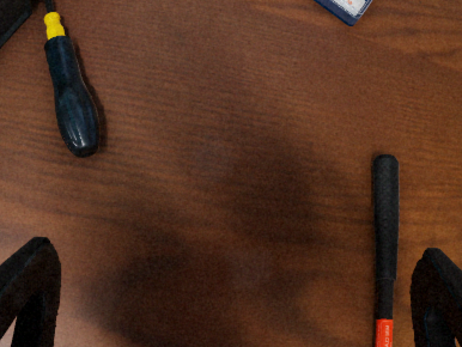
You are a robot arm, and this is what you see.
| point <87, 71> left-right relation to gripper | left |
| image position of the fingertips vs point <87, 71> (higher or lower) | lower |
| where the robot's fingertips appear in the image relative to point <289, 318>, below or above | above |
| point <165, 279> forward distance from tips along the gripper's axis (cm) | 7.0 |
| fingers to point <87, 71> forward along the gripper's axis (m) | 0.167 |
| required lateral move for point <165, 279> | left |
